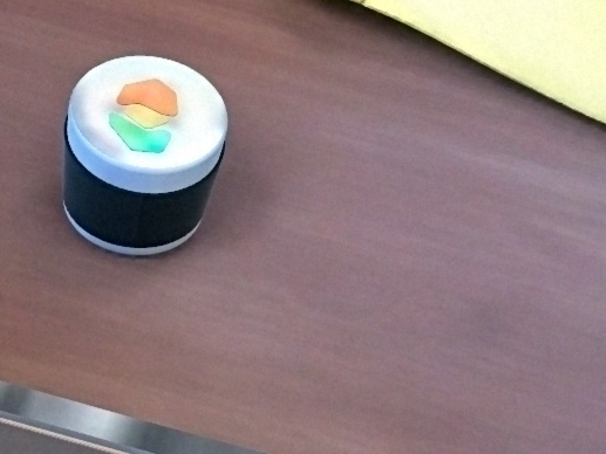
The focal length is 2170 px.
Q1. How far away from the viewer does the sushi roll sit? Tell me briefly.
A1. About 41.7 centimetres from the camera.

Q2. The sushi roll width? Tell me briefly.
A2. 3.1 centimetres

